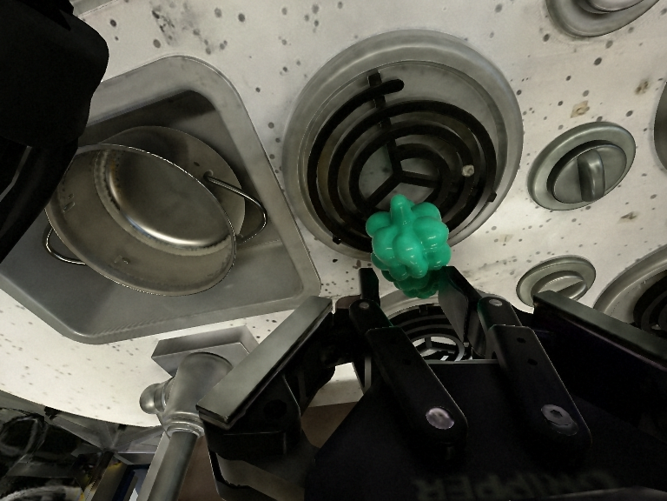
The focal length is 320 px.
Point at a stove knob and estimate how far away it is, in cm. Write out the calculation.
Location: (577, 179)
Opposite edges: (567, 152), (605, 191)
Size in pixels = √((605 − 567)² + (191 − 152)²) = 54 px
True size ≈ 3.0 cm
Distance = focal length × true size / size in pixels = 320 × 3.0 / 54 = 17.8 cm
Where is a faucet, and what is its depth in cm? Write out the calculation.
Location: (172, 477)
Opposite edges: (160, 463), (186, 472)
Size in pixels = √((186 − 160)² + (472 − 463)²) = 28 px
True size ≈ 2.0 cm
Distance = focal length × true size / size in pixels = 320 × 2.0 / 28 = 22.9 cm
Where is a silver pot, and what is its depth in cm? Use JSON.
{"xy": [188, 210], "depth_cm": 28.6}
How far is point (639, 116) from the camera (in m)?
0.166
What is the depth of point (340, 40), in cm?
14.8
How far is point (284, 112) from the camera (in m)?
0.169
